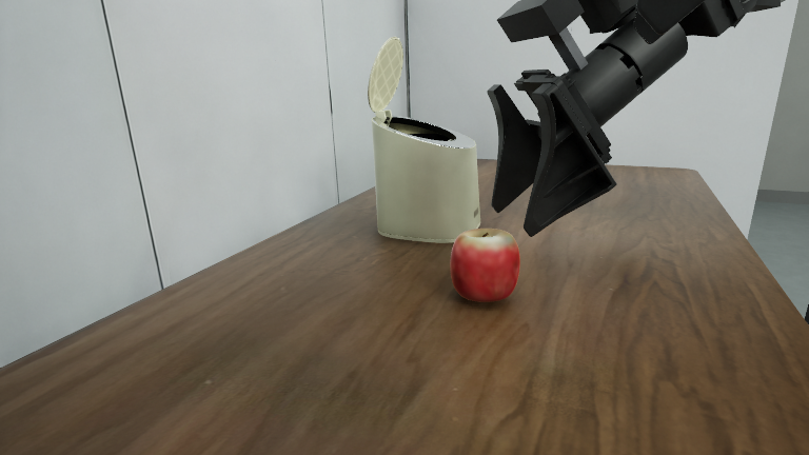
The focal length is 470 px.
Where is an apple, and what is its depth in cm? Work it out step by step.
Pixel: (490, 259)
Opposite edges: (485, 228), (485, 302)
Apparent size = 302 - 228 = 74 px
Actual size: about 7.2 cm
Distance from the camera = focal length * actual size / apparent size = 470 * 7.2 / 74 = 45.7 cm
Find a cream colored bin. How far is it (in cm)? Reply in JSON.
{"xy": [426, 194], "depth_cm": 59.6}
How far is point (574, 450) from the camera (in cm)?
27.4
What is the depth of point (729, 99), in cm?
95.1
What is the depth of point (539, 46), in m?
1.061
